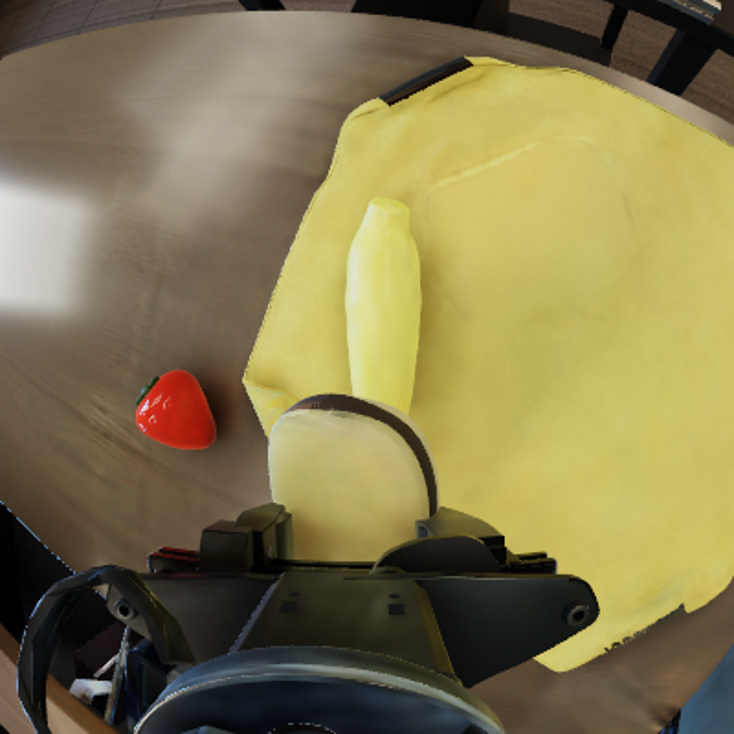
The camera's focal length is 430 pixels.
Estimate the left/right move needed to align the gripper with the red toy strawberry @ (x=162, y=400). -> left by 9.7 centimetres
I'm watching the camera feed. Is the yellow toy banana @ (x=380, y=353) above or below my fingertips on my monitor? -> above
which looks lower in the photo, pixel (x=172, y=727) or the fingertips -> pixel (x=172, y=727)
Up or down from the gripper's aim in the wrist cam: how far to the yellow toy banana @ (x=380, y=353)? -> up by 6.6 centimetres
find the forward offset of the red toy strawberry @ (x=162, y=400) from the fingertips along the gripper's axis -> 5.3 centimetres
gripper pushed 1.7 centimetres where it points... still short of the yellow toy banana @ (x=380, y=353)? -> yes
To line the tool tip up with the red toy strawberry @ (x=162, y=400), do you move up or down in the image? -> up
